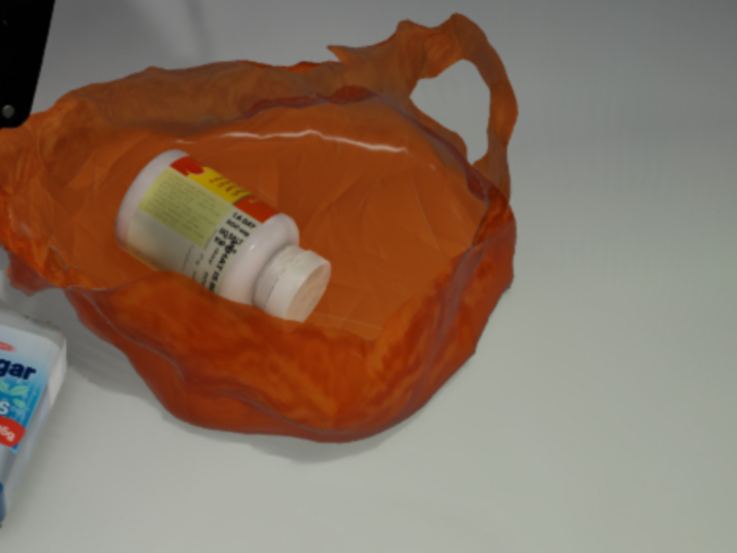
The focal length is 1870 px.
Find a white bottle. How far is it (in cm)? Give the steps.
Pixel: (214, 218)
Edge pixels: (129, 186), (266, 270)
Size in pixels = √((266 − 129)² + (270 − 186)²) = 161 px
Real size ≈ 7.7 cm
Depth = focal length × real size / size in pixels = 1870 × 7.7 / 161 = 89.4 cm
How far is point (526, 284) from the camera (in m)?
0.92
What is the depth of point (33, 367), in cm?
83.6
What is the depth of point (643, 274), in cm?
92.3
